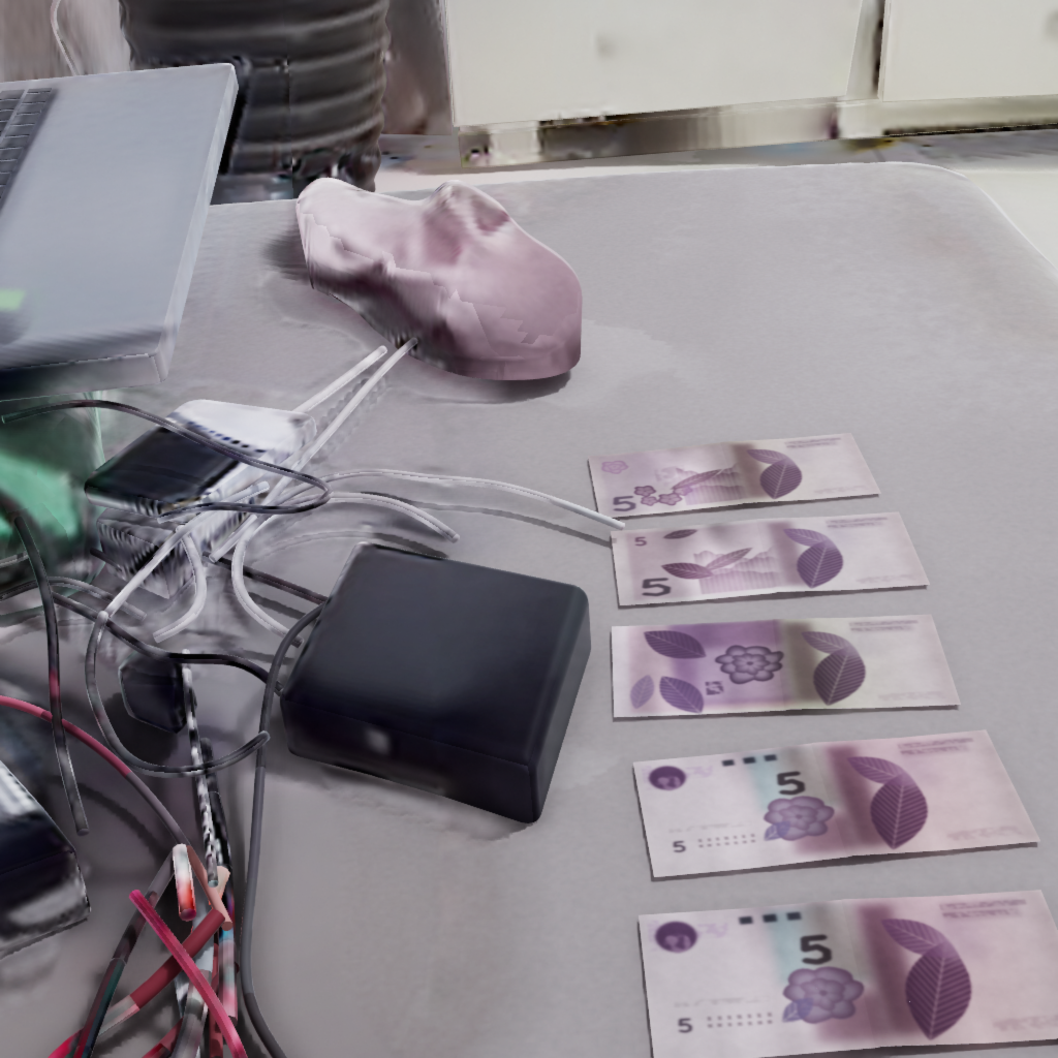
Operator: Can you measure the small pink cloth at [493, 278] to the purple banknote at [789, 973]? (Unit: m) No need to be exact. Leave out the unit.
Robot: 0.48
Operator: Jaw opening for the black box at [433, 639]? (Unit: m) No need to be exact. Leave out the unit.
Robot: 0.11
Operator: Between the purple banknote at [789, 973] and the small pink cloth, what's closest to the camera?
Robot: purple banknote
